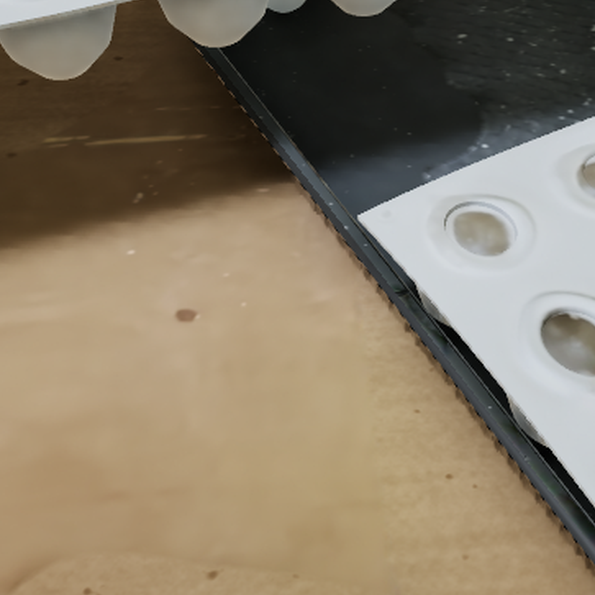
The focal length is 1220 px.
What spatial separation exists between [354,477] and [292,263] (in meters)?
0.097

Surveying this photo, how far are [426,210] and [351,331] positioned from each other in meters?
0.055

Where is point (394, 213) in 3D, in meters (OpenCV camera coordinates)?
(0.032, -0.028, 0.407)

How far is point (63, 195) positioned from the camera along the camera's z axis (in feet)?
1.593

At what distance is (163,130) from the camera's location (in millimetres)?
511

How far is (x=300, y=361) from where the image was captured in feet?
1.397

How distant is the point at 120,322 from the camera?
1.444 feet

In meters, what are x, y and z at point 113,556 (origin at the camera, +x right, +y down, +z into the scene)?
(-0.055, 0.077, 0.377)

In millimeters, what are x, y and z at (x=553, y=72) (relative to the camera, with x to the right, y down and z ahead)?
(112, -99, 527)

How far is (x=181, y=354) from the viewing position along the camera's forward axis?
0.429m

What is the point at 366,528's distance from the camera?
0.380 metres

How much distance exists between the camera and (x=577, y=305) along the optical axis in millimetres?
373

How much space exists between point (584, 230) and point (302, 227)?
11.8 centimetres

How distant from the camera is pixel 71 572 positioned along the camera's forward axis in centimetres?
37.4

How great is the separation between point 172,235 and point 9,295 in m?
0.064

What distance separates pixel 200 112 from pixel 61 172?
0.065 metres

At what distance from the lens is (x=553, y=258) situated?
0.387 meters

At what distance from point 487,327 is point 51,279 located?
0.171 meters
